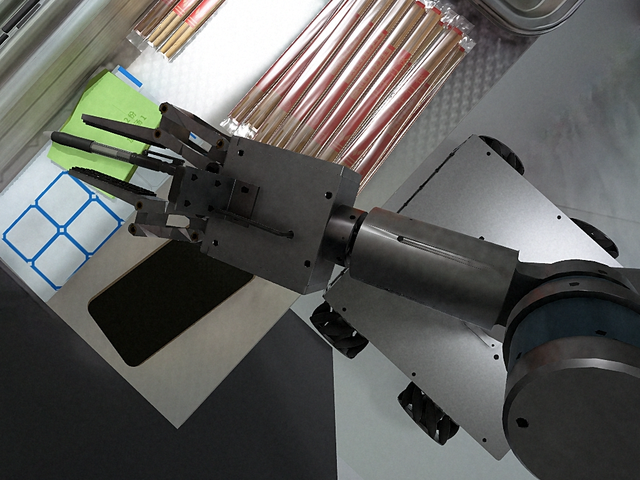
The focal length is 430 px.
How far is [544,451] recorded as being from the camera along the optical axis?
0.502 ft

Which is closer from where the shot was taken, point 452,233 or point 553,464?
point 553,464

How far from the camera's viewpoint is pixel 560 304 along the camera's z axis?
0.179 metres

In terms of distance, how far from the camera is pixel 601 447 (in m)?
0.144

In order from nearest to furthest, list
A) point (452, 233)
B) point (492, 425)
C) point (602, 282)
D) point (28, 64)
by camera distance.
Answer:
point (602, 282) < point (452, 233) < point (28, 64) < point (492, 425)

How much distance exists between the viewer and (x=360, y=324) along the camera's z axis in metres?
1.046

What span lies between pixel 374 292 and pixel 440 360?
23.0 centimetres

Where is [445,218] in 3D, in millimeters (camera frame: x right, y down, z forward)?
(309, -53, 1047)

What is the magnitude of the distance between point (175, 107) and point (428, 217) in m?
0.833

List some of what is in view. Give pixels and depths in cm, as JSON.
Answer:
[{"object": "chopstick packet", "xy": [312, 75], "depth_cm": 37.3}, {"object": "black phone", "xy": [196, 283], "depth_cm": 39.5}]

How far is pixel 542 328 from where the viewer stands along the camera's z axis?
169 millimetres

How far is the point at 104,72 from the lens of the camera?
1.326 ft

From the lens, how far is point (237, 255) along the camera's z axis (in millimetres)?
274

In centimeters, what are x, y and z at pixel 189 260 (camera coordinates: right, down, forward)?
(-12.1, 1.9, 39.6)

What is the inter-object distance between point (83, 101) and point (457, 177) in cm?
85.7

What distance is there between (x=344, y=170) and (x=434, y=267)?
76 millimetres

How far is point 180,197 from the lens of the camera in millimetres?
251

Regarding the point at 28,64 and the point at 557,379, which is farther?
the point at 28,64
